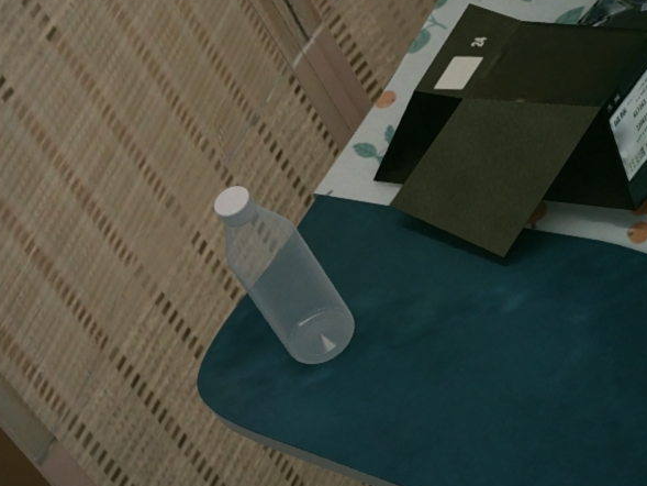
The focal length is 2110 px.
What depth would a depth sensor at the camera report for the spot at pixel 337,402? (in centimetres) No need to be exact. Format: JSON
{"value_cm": 163}

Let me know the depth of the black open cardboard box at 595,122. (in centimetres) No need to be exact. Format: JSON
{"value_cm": 168}

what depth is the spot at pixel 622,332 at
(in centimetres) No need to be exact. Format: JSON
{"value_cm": 156}

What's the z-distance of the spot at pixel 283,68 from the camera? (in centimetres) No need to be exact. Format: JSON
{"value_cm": 202}

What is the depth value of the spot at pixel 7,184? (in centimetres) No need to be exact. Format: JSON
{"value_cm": 174}

